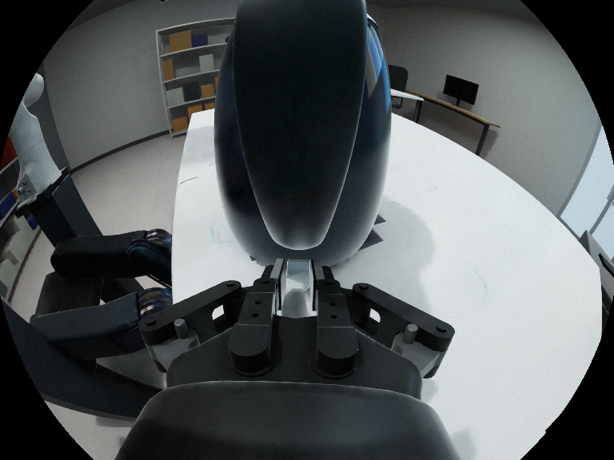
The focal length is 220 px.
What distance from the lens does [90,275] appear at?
0.444 metres

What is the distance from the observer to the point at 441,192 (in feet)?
0.978

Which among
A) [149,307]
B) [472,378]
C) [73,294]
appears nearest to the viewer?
[472,378]

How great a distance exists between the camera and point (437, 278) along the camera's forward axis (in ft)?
0.590

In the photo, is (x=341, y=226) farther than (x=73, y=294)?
No

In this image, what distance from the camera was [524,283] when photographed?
165 millimetres

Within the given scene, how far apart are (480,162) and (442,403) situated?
2.025ft

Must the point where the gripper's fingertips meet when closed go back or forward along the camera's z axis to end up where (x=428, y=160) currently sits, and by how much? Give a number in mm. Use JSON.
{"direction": "forward", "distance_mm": 240}

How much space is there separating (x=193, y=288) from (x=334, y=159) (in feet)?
0.545

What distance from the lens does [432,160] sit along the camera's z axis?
0.396 metres

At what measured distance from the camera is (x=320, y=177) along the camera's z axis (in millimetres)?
63

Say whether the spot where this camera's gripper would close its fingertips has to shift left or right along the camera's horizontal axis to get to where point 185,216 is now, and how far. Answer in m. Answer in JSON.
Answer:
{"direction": "left", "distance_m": 0.140}

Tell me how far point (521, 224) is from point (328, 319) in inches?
16.60

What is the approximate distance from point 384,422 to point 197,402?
26mm

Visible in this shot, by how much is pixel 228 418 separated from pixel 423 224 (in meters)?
0.269

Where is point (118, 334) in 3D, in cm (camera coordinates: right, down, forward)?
(-38.0, 21.1, 28.2)

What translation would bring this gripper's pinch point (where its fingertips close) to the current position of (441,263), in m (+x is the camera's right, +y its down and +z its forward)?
(0.147, 0.002, 0.041)

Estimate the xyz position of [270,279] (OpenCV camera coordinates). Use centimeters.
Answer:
(-2.0, 2.7, 11.7)

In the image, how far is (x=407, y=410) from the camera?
2.2 centimetres

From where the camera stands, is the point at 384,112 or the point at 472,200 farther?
the point at 472,200

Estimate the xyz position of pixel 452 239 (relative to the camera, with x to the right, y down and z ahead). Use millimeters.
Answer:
(176, 11, 220)

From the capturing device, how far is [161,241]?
48.2 centimetres

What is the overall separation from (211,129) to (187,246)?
434 mm

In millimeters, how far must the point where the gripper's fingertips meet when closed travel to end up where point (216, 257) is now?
89

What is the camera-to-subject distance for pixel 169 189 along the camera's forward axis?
1.656 metres

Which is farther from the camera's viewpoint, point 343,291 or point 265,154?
point 343,291

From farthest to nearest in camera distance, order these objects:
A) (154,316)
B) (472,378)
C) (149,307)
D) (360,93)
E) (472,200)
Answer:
(149,307)
(472,200)
(472,378)
(154,316)
(360,93)
